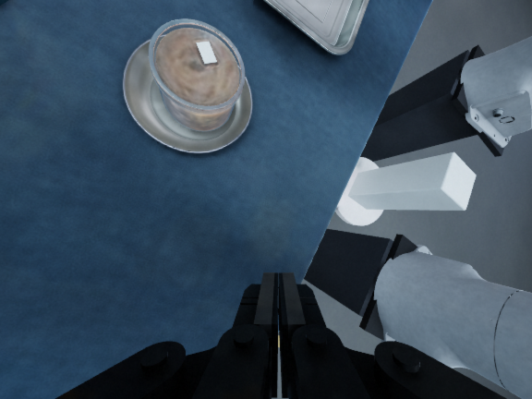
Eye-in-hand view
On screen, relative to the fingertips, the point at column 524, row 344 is lower.
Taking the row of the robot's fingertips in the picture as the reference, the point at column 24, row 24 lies above it.
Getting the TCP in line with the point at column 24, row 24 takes 10in to the left and 8in up.
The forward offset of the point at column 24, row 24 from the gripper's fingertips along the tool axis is 5in.
